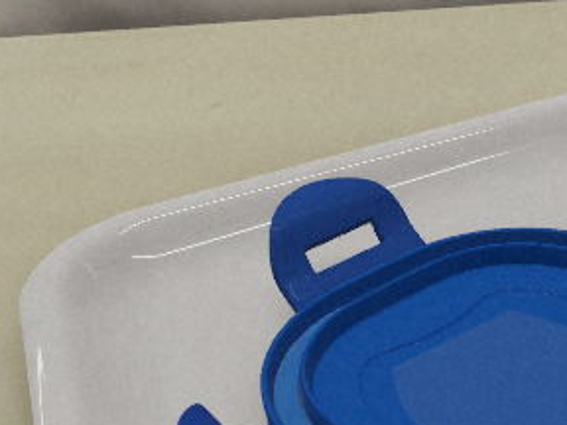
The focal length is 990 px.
[request] What depth would a depth sensor at the camera report for the spot at pixel (449, 101)? A rough figure will do.
[reply] 30 cm
[request] What's the depth to the spot at pixel (469, 95)? A rough figure will do.
[reply] 30 cm
[request] Looking at this photo, what's the depth of the spot at pixel (331, 8)? A rough figure will do.
[reply] 41 cm
[request] What's the depth of the spot at pixel (150, 266) in this frame? A rough figure will do.
[reply] 23 cm
